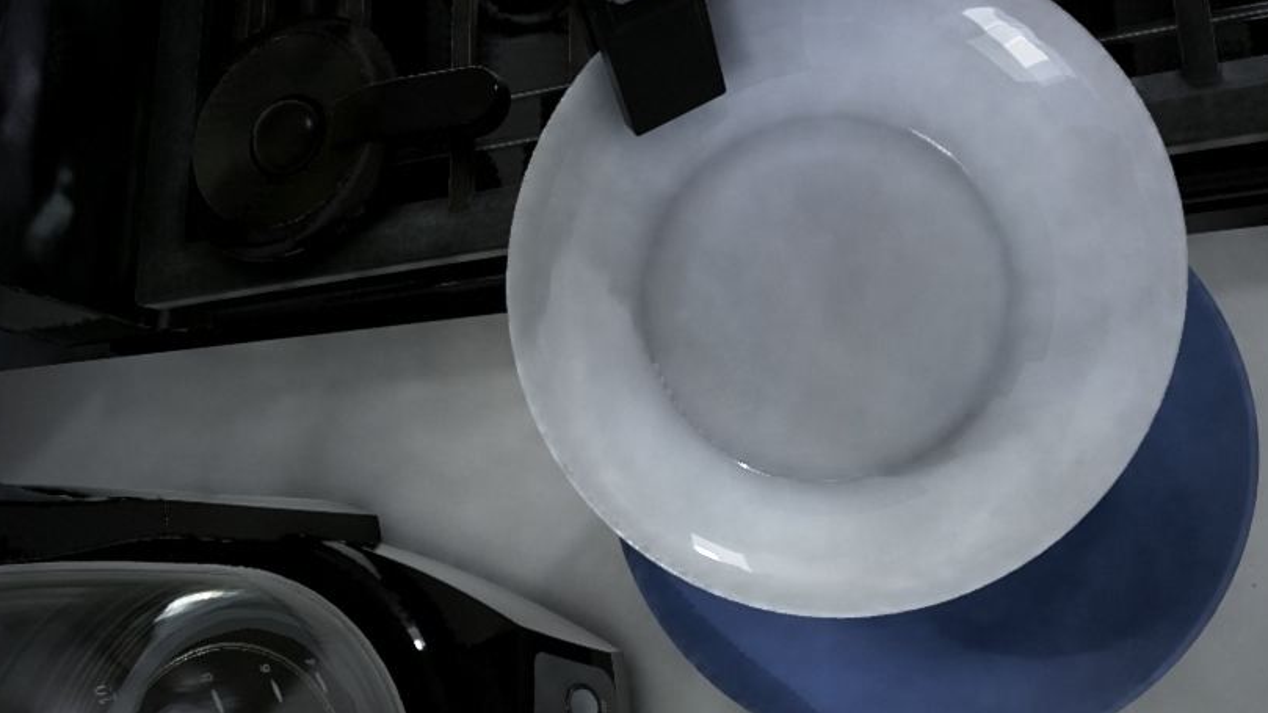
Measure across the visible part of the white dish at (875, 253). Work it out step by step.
Physical size ~ 13.7 cm
Edge pixels: (506, 302), (1186, 302)
Apparent size = 1186 - 506 = 680 px
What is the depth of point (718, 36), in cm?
17.2
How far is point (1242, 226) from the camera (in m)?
0.318
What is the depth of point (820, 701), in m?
0.244
